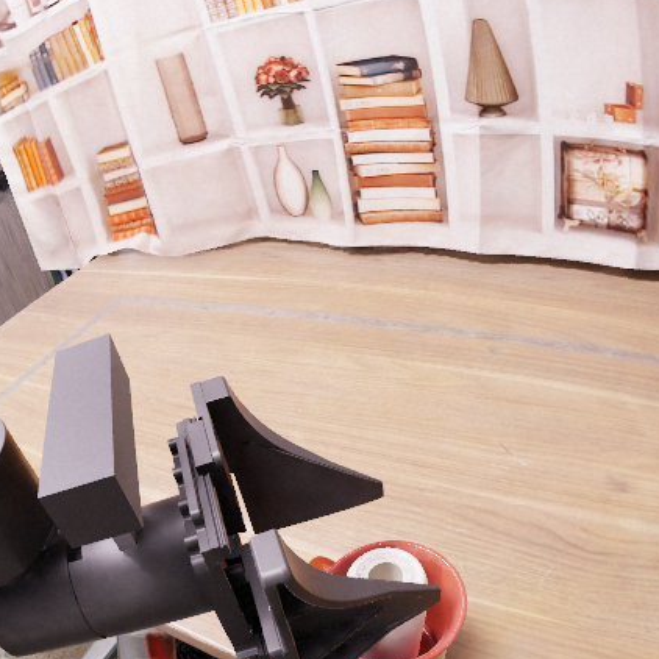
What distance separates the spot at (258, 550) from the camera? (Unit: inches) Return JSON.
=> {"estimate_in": 6.9}
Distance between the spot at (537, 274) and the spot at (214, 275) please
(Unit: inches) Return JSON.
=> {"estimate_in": 20.7}
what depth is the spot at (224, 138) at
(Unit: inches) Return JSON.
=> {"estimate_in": 37.0}
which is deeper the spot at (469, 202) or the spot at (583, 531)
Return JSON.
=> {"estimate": "spot at (469, 202)"}
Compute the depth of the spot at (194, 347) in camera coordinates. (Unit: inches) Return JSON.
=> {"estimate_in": 29.3}
